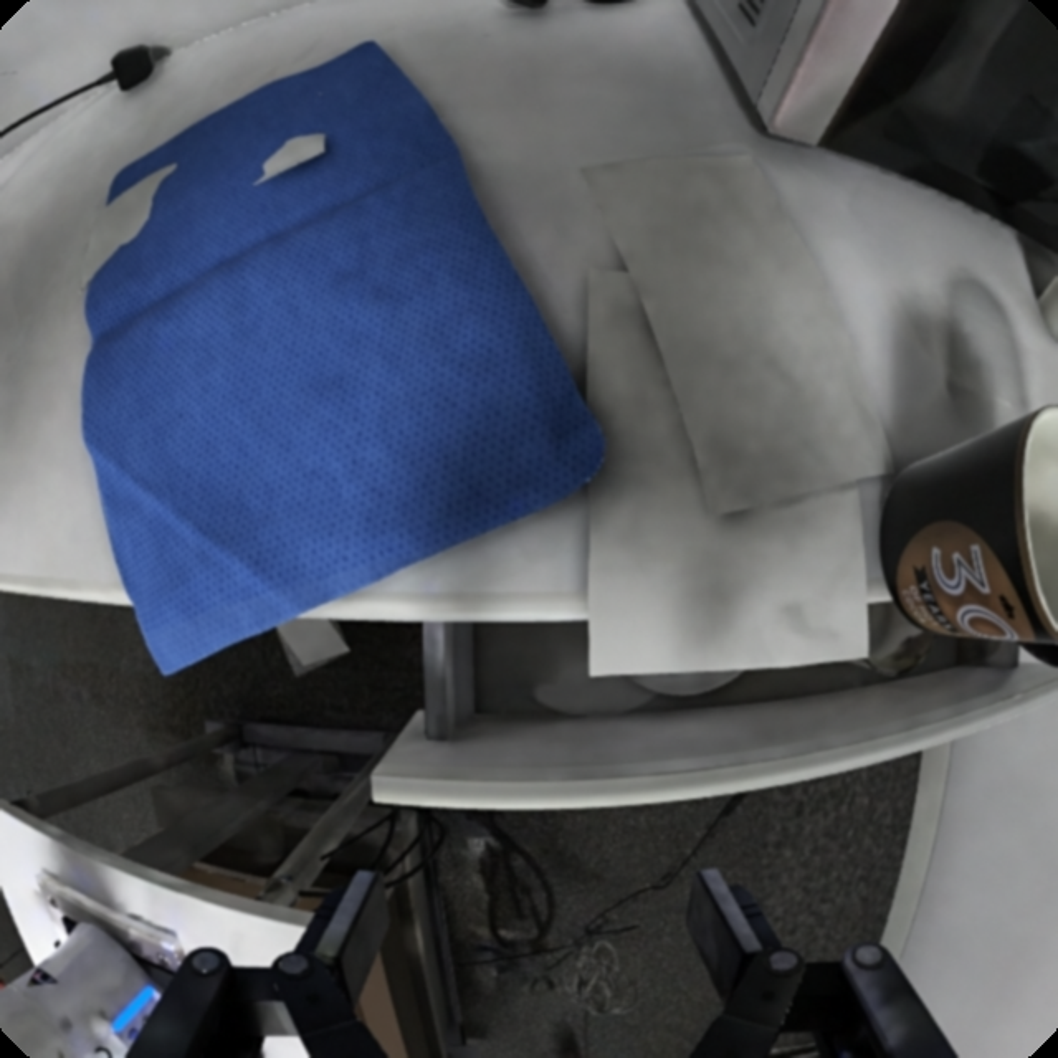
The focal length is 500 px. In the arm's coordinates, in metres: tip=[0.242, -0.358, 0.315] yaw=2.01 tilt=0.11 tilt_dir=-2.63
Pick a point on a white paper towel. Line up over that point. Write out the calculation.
White paper towel: at (797, 579)
Spot straight below the gripper: (534, 703)
Error right in the image ≈ 0.111 m
Error up in the image ≈ 0.091 m
Image right, in the arm's axes = (cos(yaw), sin(yaw)) = (cos(2.01), sin(2.01)) = (-0.425, 0.905)
Image up, in the arm's axes = (-sin(yaw), cos(yaw)) = (-0.905, -0.425)
Move = error right × image right + error up × image up = 0.111 × (-0.425, 0.905) + 0.091 × (-0.905, -0.425) = (-0.130, 0.062) m
Goal = tip + move = (0.242, -0.358) + (-0.130, 0.062) = (0.112, -0.296) m
Length of the move = √((-0.130)² + 0.062²) = 0.144 m
Already lined up (within 0.02 m)? 0.144 ≥ 0.02, so no
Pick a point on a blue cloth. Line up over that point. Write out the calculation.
Blue cloth: at (271, 336)
Spot straight below the gripper: (534, 703)
Error right in the image ≈ -0.124 m
Error up in the image ≈ 0.203 m
Image right, in the arm's axes = (cos(yaw), sin(yaw)) = (cos(2.01), sin(2.01)) = (-0.425, 0.905)
Image up, in the arm's axes = (-sin(yaw), cos(yaw)) = (-0.905, -0.425)
Move = error right × image right + error up × image up = -0.124 × (-0.425, 0.905) + 0.203 × (-0.905, -0.425) = (-0.131, -0.198) m
Goal = tip + move = (0.242, -0.358) + (-0.131, -0.198) = (0.111, -0.556) m
Length of the move = √((-0.131)² + (-0.198)²) = 0.237 m
Already lined up (within 0.02 m)? 0.237 ≥ 0.02, so no
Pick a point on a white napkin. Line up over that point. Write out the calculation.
White napkin: at (721, 237)
Spot straight below the gripper: (534, 703)
Error right in the image ≈ 0.096 m
Error up in the image ≈ 0.263 m
Image right, in the arm's axes = (cos(yaw), sin(yaw)) = (cos(2.01), sin(2.01)) = (-0.425, 0.905)
Image up, in the arm's axes = (-sin(yaw), cos(yaw)) = (-0.905, -0.425)
Move = error right × image right + error up × image up = 0.096 × (-0.425, 0.905) + 0.263 × (-0.905, -0.425) = (-0.279, -0.025) m
Goal = tip + move = (0.242, -0.358) + (-0.279, -0.025) = (-0.037, -0.383) m
Length of the move = √((-0.279)² + (-0.025)²) = 0.280 m
Already lined up (within 0.02 m)? 0.280 ≥ 0.02, so no
